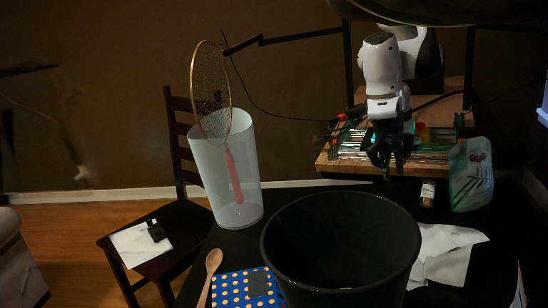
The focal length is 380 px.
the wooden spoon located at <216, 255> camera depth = 109 centimetres
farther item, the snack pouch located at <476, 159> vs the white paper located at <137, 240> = The white paper
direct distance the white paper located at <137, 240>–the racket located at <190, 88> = 107 centimetres
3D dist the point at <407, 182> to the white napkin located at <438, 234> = 35 centimetres
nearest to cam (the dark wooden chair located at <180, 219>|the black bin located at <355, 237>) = The black bin
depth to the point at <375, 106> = 87 centimetres
